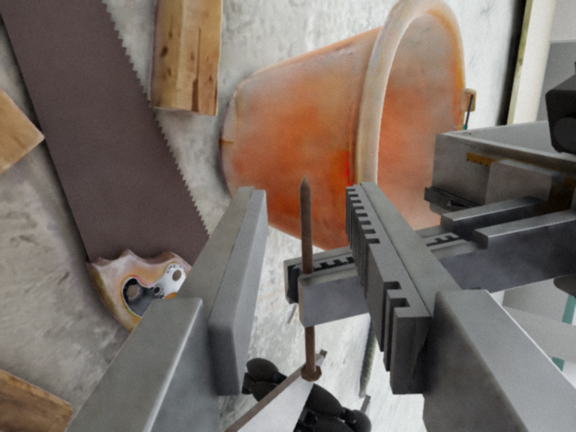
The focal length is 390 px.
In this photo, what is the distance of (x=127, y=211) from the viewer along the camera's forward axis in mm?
336

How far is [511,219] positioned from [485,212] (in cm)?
1.2

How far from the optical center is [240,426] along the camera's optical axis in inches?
12.01

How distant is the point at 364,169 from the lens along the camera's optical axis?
0.891 ft

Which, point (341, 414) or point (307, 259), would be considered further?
point (341, 414)

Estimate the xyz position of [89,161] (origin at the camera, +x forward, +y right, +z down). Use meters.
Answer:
(0.303, -0.155, -0.042)

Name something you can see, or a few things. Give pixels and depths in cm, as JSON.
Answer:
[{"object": "nail", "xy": [305, 202], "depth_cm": 9.5}, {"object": "long brown batten", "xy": [189, 42], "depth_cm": 32.8}]

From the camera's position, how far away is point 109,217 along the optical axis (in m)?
0.322

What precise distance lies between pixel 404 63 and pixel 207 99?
226 mm

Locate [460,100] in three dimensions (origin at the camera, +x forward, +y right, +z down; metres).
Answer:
(0.445, 0.198, -0.132)

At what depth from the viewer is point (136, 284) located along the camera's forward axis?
1.108ft

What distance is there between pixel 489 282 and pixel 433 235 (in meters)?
0.021

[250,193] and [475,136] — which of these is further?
[475,136]

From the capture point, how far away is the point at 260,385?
43.9 centimetres

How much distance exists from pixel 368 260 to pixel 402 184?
18.46 inches

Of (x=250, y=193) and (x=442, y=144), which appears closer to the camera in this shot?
(x=250, y=193)

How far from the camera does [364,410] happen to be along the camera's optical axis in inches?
21.87

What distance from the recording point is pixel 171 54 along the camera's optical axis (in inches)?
12.83
